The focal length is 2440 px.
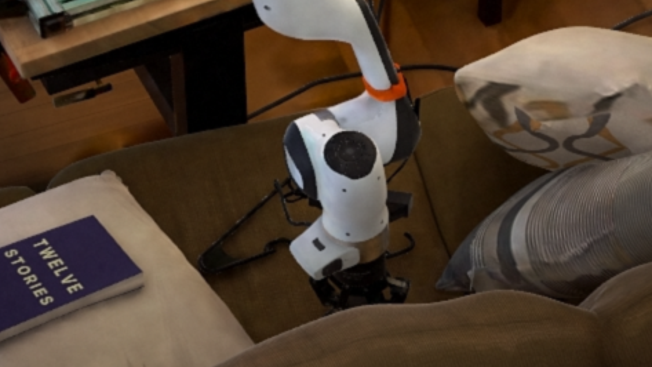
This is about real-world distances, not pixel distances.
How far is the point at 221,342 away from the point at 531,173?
1.980 feet

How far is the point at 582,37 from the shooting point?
3.387 meters

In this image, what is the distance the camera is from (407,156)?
127.72 inches

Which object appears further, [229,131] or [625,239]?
[229,131]

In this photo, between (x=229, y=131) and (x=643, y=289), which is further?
(x=229, y=131)

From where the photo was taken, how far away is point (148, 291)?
10.789ft

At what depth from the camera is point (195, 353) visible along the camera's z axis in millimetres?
3254

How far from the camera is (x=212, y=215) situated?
11.711 feet

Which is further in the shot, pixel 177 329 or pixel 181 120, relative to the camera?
pixel 181 120

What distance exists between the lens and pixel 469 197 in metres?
3.588

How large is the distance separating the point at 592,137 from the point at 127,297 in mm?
669

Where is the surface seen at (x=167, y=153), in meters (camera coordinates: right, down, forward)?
(-0.238, -0.044, 3.657)

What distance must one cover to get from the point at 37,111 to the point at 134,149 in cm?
78.6

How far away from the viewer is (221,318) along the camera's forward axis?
3.318 metres

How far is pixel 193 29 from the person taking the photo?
3.585 metres

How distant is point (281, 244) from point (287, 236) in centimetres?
1.8

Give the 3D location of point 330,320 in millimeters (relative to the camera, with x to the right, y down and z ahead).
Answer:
(5, 168, 2996)

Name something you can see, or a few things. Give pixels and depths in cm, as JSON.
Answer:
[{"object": "purple book", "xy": [3, 297], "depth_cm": 324.0}]
